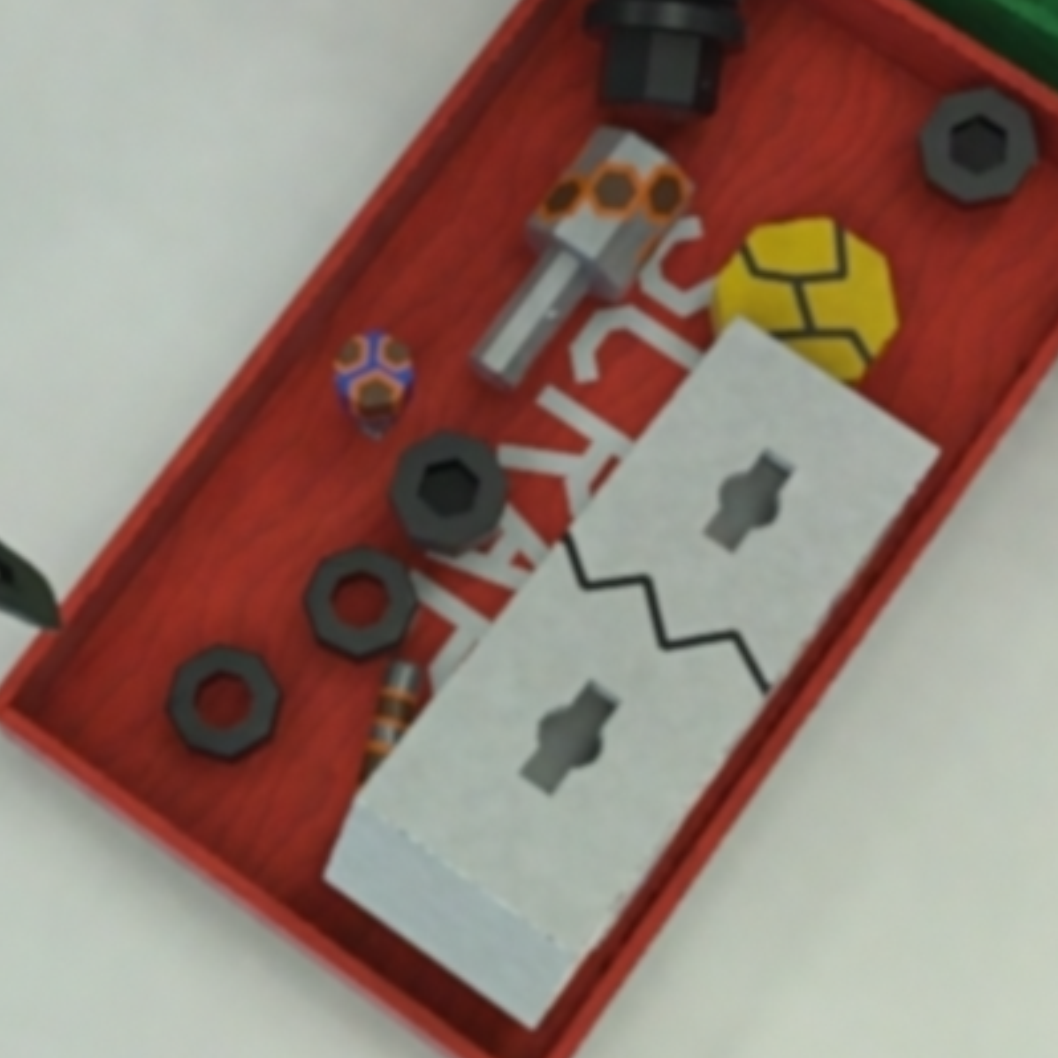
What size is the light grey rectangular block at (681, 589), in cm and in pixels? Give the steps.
Real size ≈ 15.2 cm
Endpoints: (421, 947), (834, 379)
Apparent size = sqrt((834 - 421)^2 + (947 - 379)^2) = 702 px
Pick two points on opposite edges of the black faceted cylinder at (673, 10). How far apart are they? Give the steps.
Real size ≈ 3.5 cm
Endpoints: (584, 10), (739, 10)
Apparent size = 739 - 584 = 155 px
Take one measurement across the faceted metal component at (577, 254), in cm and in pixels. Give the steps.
Real size ≈ 6.4 cm
Endpoints: (487, 378), (656, 148)
Apparent size = sqrt((656 - 487)^2 + (378 - 148)^2) = 285 px
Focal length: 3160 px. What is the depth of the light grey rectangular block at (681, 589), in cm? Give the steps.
Distance from the camera = focal length * real size / apparent size = 3160 * 15.2 / 702 = 68.4 cm
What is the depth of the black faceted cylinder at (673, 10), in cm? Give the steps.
Distance from the camera = focal length * real size / apparent size = 3160 * 3.5 / 155 = 71.4 cm
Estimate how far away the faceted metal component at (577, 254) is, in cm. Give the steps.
Distance from the camera = focal length * real size / apparent size = 3160 * 6.4 / 285 = 71.0 cm
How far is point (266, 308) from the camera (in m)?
0.730
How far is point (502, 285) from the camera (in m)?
0.724
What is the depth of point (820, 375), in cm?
67.7
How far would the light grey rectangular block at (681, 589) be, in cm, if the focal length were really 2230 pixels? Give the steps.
Distance from the camera = focal length * real size / apparent size = 2230 * 15.2 / 702 = 48.3 cm
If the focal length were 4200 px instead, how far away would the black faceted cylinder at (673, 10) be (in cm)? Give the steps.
Distance from the camera = focal length * real size / apparent size = 4200 * 3.5 / 155 = 94.8 cm
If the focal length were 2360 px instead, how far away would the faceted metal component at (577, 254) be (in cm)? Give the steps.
Distance from the camera = focal length * real size / apparent size = 2360 * 6.4 / 285 = 53.0 cm
